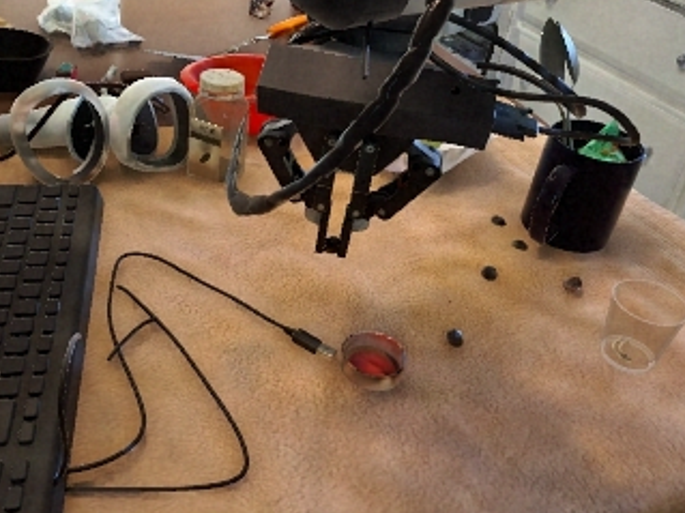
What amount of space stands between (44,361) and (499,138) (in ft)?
1.927

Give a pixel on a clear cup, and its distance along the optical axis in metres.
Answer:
(634, 348), 0.611 metres

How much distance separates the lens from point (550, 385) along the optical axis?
24.02 inches

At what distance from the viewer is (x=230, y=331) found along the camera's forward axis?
0.596m

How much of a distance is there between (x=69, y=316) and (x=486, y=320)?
319 millimetres

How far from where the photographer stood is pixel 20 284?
1.866 ft

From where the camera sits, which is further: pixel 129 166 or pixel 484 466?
pixel 129 166

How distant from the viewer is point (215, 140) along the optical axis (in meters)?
0.725

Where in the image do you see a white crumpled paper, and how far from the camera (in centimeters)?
(65, 20), 97.3 centimeters

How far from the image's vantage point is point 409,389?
22.93 inches

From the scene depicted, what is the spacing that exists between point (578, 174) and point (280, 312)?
0.946ft

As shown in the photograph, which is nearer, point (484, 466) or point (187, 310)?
point (484, 466)

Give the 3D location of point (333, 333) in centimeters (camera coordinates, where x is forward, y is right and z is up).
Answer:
(61.6, -0.8, -5.7)

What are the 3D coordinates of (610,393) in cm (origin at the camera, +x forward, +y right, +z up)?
(61.5, 19.1, -9.7)

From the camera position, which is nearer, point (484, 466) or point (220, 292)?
point (484, 466)

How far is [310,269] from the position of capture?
67.3cm

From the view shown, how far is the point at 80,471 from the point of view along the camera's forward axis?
465 mm

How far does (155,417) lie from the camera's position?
0.518m

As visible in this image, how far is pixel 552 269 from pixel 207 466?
1.201 feet
